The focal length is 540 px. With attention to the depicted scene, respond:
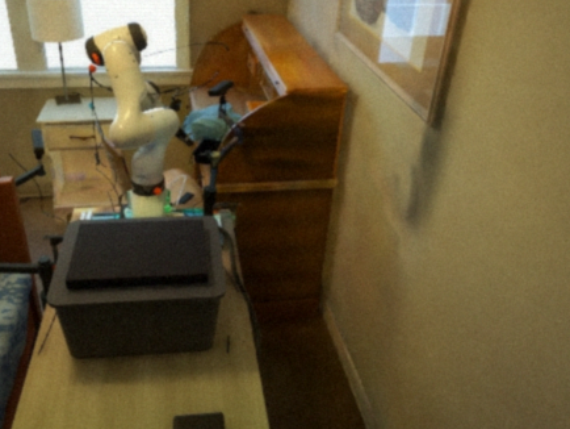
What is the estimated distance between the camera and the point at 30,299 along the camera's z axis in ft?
6.740

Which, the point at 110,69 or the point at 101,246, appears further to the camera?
the point at 110,69

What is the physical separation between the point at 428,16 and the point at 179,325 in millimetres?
1090

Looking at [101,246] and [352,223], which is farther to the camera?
[352,223]

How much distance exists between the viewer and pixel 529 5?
115.9 centimetres

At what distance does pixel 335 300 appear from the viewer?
2.631 meters

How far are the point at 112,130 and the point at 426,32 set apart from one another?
100.4 cm

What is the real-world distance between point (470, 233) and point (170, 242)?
80.0cm

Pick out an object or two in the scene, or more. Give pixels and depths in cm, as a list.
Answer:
- black rectangular slab (137, 244): 148.4 cm
- table lamp (47, 23): 275.6 cm

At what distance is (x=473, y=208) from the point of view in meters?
1.423

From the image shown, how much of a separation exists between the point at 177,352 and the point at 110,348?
180 mm

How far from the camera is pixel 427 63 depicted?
155.1 centimetres

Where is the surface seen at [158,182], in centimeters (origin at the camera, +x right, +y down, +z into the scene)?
(-44.6, -11.3, 188.1)

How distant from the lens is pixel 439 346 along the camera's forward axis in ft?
5.423

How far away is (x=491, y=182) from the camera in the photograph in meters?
1.338

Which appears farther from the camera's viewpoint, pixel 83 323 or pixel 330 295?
pixel 330 295

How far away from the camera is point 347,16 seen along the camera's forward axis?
85.15 inches

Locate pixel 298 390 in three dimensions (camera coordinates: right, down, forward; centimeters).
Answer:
(5.5, 75.4, 239.1)
